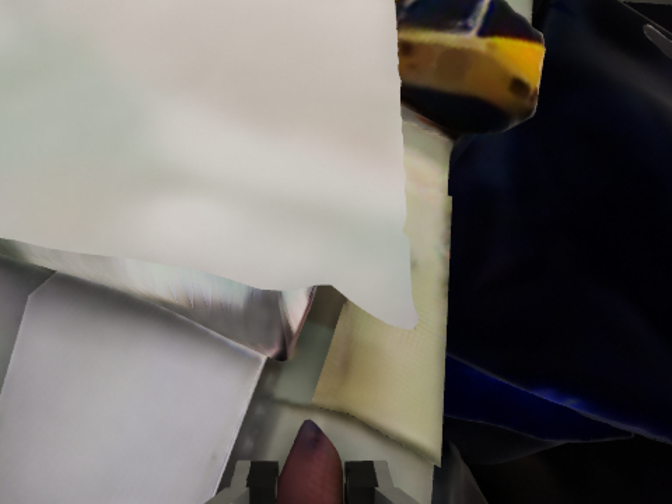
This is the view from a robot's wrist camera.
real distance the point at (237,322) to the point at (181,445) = 5.2 centimeters
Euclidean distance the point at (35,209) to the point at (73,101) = 6.5 centimeters
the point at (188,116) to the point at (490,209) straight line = 20.9 centimeters
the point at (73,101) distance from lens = 20.0 centimeters
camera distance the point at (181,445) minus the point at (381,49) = -6.4 centimeters
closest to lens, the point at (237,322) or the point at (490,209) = The point at (237,322)
